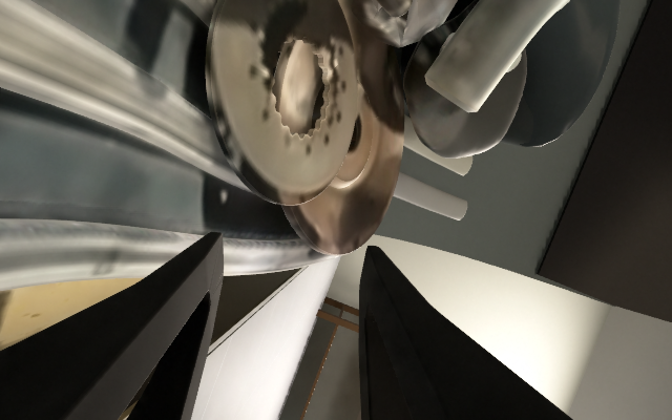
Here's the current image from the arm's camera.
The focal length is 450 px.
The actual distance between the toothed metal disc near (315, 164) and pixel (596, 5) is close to 17.2 cm.
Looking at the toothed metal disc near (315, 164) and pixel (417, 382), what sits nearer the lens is pixel (417, 382).
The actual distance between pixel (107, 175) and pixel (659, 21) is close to 47.5 cm.
